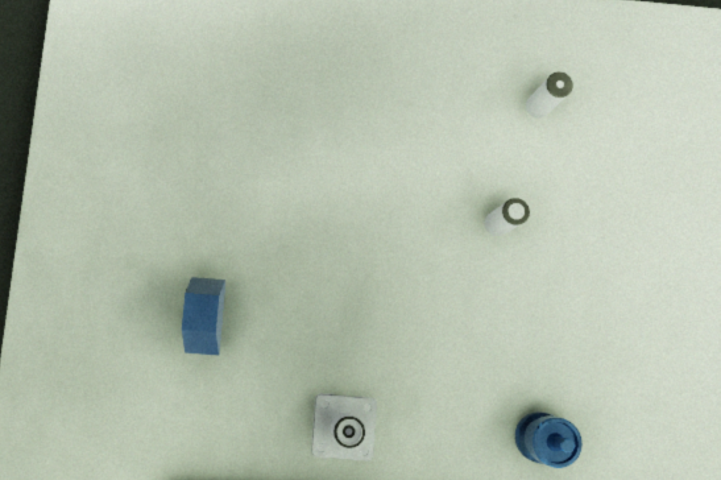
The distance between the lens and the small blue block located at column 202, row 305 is 19.6 cm.
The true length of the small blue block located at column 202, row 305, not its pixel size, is 2.1 cm.
